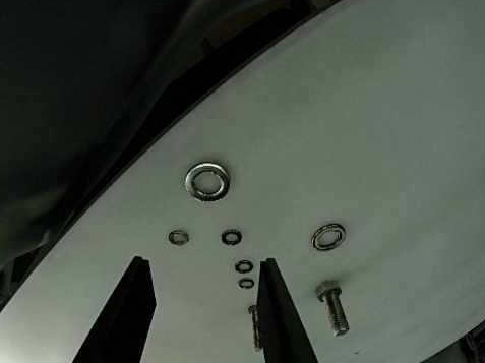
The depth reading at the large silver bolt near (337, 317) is 9 inches.
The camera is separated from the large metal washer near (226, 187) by 8 inches.
